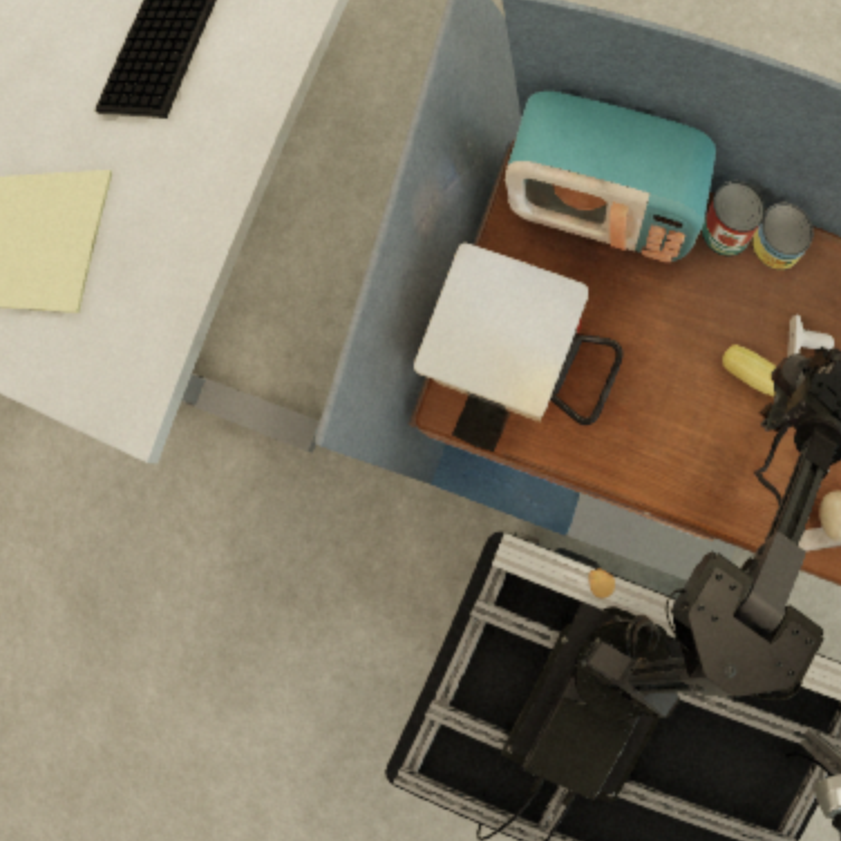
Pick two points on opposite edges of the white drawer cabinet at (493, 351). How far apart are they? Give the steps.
Physical size: about 14.8 cm
Edge pixels: (427, 326), (558, 376)
Apparent size = sqrt((558 - 427)^2 + (376 - 326)^2) = 140 px
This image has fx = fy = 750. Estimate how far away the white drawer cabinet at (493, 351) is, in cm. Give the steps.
Depth = focal length * physical size / apparent size = 750 * 14.8 / 140 = 79.3 cm
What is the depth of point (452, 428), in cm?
86.5
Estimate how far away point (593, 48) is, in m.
0.64
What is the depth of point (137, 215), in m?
0.98
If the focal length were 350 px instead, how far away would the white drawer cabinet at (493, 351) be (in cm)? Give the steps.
Depth = focal length * physical size / apparent size = 350 * 14.8 / 140 = 37.0 cm
